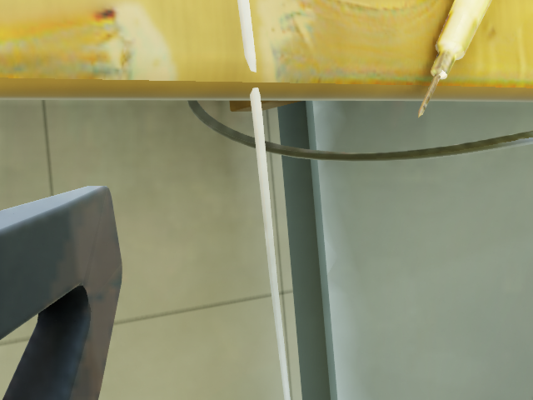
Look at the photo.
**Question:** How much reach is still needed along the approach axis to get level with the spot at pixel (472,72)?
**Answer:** Still 127 millimetres.

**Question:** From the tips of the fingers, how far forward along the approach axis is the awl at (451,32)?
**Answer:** Approximately 116 millimetres.

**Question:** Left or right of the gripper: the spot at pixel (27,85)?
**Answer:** Should be left.

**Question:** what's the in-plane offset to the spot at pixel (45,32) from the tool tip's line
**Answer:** It needs 62 millimetres to the left and 7 millimetres up.

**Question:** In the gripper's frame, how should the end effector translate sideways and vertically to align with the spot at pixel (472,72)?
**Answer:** To line the gripper up with the spot at pixel (472,72) in its own frame, it should move 39 millimetres to the right and 25 millimetres down.

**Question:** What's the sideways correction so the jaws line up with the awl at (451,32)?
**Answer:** I'd say 30 millimetres to the right.

